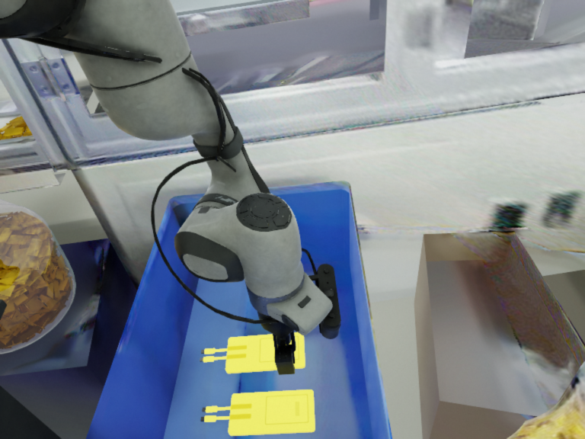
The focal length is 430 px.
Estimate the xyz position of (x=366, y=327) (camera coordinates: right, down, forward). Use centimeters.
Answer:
(11.5, 16.9, 67.3)

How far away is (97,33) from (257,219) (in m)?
0.258

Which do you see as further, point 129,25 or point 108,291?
point 108,291

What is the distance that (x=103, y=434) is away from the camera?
1.786 ft

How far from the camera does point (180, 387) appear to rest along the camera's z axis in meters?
0.786

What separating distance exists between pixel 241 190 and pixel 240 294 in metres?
0.366

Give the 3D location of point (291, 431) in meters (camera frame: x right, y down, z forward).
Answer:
(-0.002, 0.344, 0.698)

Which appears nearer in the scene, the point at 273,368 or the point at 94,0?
the point at 94,0

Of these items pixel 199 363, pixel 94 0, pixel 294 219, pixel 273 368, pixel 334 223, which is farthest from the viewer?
pixel 334 223

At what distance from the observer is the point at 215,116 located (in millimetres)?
527

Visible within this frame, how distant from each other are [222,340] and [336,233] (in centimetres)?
32.0

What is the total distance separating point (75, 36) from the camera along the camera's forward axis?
0.385 m

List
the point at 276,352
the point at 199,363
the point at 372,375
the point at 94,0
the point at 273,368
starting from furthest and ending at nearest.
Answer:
the point at 199,363
the point at 273,368
the point at 276,352
the point at 372,375
the point at 94,0

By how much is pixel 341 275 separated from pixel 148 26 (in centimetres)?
66.9

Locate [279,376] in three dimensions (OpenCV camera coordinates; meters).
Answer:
(-0.023, 0.286, 0.781)

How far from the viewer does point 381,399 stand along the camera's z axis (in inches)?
21.03

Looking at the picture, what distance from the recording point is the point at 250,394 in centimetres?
74.4

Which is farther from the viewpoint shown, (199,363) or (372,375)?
(199,363)

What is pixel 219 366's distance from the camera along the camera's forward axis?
0.809 metres

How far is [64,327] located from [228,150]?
1.971 ft

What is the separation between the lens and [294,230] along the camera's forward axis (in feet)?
1.814

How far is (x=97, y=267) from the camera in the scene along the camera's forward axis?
3.384ft

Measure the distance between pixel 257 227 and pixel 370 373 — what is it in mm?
303
